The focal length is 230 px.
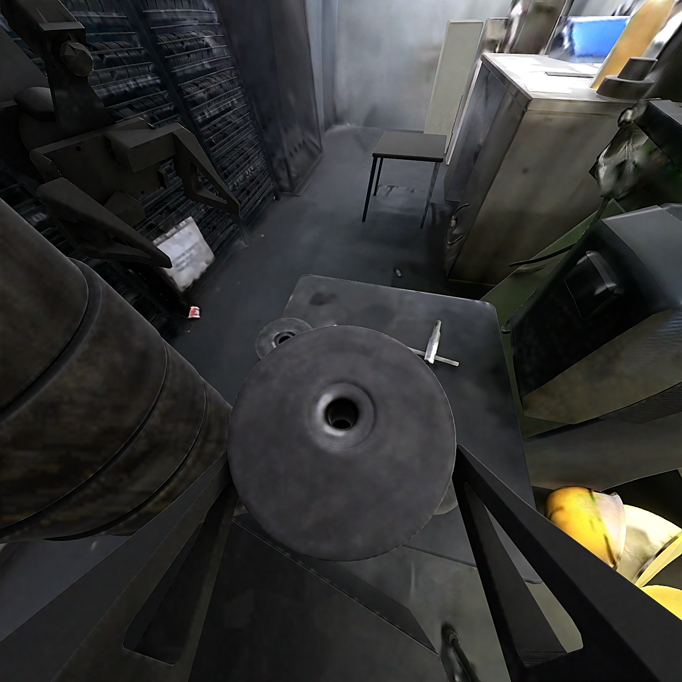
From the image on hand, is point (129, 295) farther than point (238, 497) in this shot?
Yes

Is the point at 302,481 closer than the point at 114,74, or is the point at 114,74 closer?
the point at 302,481

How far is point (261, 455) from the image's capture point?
0.303 ft

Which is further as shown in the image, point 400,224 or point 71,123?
point 400,224

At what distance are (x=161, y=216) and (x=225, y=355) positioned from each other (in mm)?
655

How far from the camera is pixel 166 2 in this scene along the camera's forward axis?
0.944 metres

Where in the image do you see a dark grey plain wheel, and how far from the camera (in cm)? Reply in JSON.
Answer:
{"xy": [291, 409], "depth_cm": 10.3}

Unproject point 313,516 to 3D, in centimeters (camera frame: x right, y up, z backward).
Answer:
(-1.0, -6.1, -8.2)

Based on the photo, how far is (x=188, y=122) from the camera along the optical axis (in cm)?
104.5

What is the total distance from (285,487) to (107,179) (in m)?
0.314

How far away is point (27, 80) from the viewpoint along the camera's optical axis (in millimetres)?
195

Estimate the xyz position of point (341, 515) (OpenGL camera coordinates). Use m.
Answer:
(0.000, -0.061, -0.082)

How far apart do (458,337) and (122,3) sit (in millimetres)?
1541

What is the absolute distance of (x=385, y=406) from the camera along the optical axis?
0.104m

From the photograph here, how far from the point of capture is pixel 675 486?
30.33 inches

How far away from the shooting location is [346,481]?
0.287 feet

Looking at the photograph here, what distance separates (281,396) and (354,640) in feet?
1.977

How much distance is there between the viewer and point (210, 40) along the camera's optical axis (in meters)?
1.159
